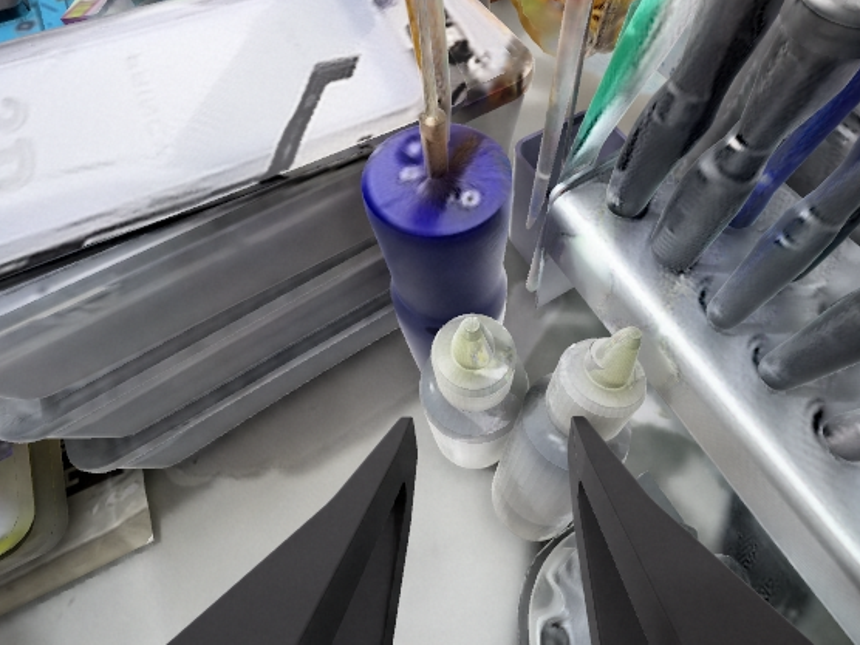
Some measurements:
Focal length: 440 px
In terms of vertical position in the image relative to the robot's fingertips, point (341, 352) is further up.
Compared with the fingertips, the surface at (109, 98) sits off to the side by 106 millimetres to the left.
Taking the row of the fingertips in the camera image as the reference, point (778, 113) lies above it.
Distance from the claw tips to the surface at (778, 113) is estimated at 92 millimetres.
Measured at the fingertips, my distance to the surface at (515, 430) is 23 millimetres.
